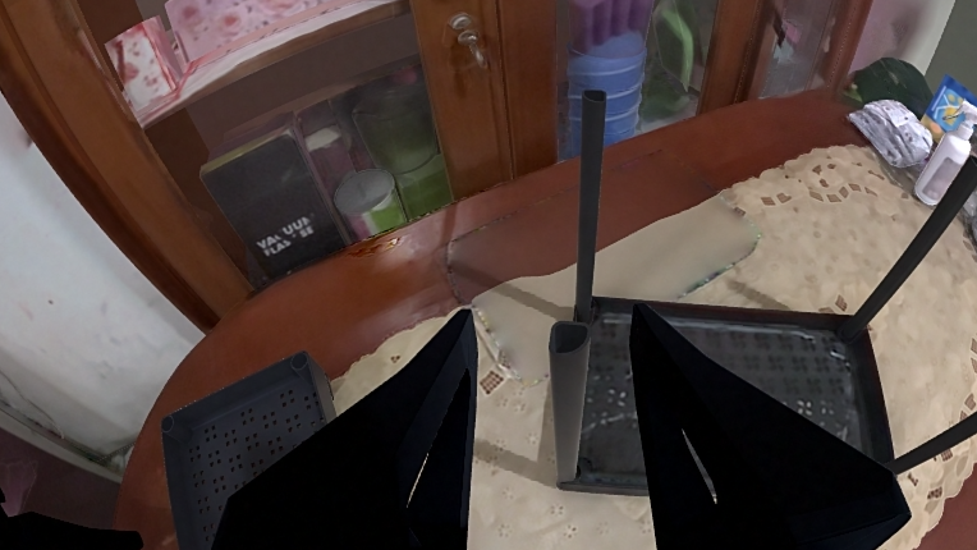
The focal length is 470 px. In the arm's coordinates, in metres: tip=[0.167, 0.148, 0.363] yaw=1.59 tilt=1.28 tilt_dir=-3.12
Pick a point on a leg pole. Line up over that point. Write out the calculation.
Leg pole: at (949, 440)
Spot straight below the gripper: (559, 501)
Error right in the picture ≈ 0.260 m
Error up in the picture ≈ -0.025 m, ignoring height (the point only appears above the landing spot because of the viewpoint)
Picture right, in the arm's axes = (cos(yaw), sin(yaw)) = (cos(1.59), sin(1.59)) = (-0.019, 1.000)
Picture up, in the arm's axes = (-sin(yaw), cos(yaw)) = (-1.000, -0.019)
Move = error right × picture right + error up × picture up = 0.260 × (-0.019, 1.000) + (-0.025) × (-1.000, -0.019) = (0.020, 0.260) m
Goal = tip + move = (0.167, 0.148) + (0.020, 0.260) = (0.187, 0.408) m
Distance to move = √(0.020² + 0.260²) = 0.261 m
Lined up already (within 0.02 m)? 0.261 ≥ 0.02, so no
